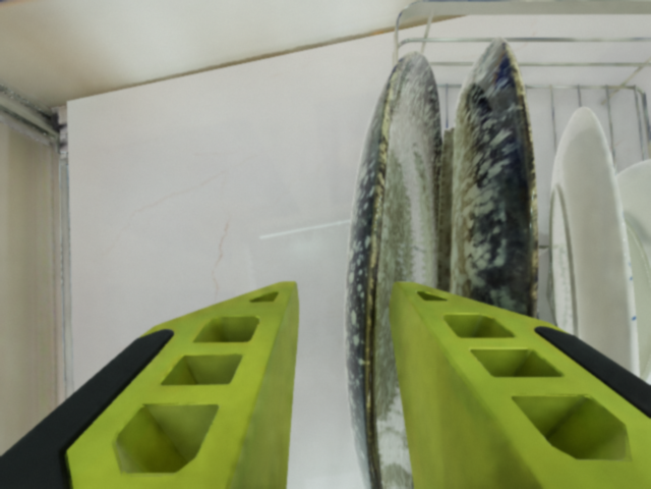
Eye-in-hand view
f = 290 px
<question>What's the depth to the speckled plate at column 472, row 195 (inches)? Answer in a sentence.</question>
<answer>It's 3.7 inches away.</answer>
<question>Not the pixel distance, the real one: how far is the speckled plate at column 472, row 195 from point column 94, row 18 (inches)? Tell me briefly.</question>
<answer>roughly 17.7 inches</answer>
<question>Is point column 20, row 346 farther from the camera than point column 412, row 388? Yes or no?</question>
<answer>yes</answer>
